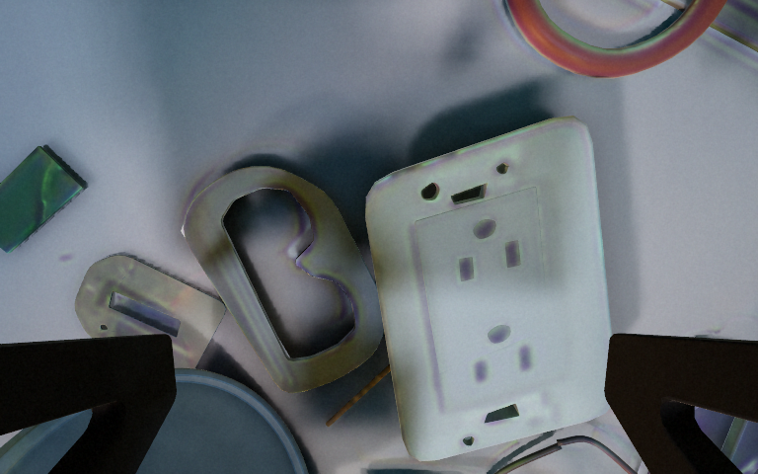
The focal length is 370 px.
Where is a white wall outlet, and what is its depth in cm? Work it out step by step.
Pixel: (476, 377)
Opposite edges: (473, 144), (522, 438)
Apparent size = √((522 − 473)² + (438 − 144)²) = 298 px
Real size ≈ 10.9 cm
Distance = focal length × real size ÷ apparent size = 370 × 10.9 ÷ 298 = 13.5 cm
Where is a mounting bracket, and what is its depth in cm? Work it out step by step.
Pixel: (196, 311)
Opposite edges: (82, 283), (209, 344)
Apparent size = √((209 − 82)² + (344 − 283)²) = 141 px
Real size ≈ 5.8 cm
Distance = focal length × real size ÷ apparent size = 370 × 5.8 ÷ 141 = 15.2 cm
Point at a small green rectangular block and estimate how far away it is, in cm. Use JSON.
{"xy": [46, 194], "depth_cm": 14.4}
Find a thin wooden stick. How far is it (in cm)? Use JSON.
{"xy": [359, 396], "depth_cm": 16.0}
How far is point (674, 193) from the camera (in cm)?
14.6
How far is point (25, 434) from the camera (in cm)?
9.3
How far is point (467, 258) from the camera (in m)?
0.13
